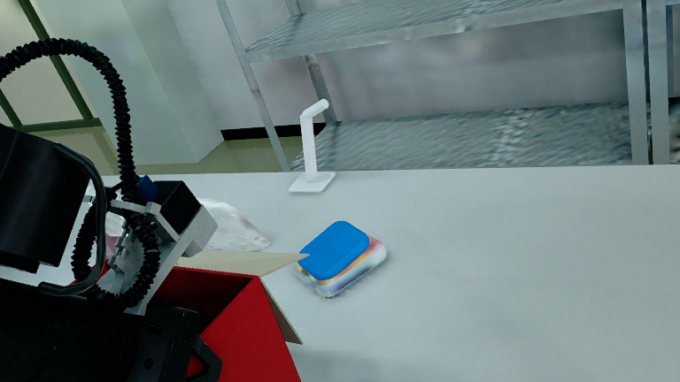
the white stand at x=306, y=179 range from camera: 1.143 metres.
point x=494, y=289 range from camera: 0.752 metres.
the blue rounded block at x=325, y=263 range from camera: 0.837 metres.
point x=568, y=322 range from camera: 0.671 metres.
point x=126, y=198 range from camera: 0.352 metres.
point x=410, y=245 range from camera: 0.887 metres.
